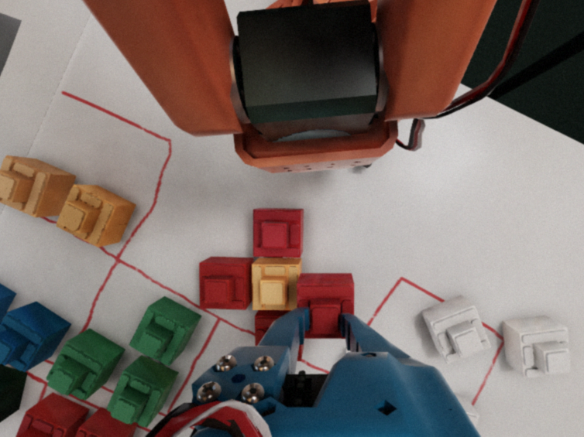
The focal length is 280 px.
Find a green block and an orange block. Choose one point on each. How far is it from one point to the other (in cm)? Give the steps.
Green block: at (90, 369), depth ≈ 19.6 cm
Orange block: at (46, 198), depth ≈ 19.0 cm
Gap across the image ≈ 12.3 cm
Depth gap = 19.6 − 19.0 = 0.6 cm
Distance = √(gap across the image² + depth gap²) = √(12.3² + 0.6²) = 12.3 cm
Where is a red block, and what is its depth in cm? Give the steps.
Pixel: (272, 231)
Edge pixels: (253, 232), (303, 232)
Apparent size = 303 − 253 = 50 px
Actual size ≈ 3.4 cm
Distance = focal length × actual size ÷ apparent size = 280 × 3.4 ÷ 50 = 19.0 cm
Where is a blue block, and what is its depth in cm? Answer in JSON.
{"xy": [25, 328], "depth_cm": 19.3}
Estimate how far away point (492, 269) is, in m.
0.205
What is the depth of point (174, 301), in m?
0.212
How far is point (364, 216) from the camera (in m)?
0.204
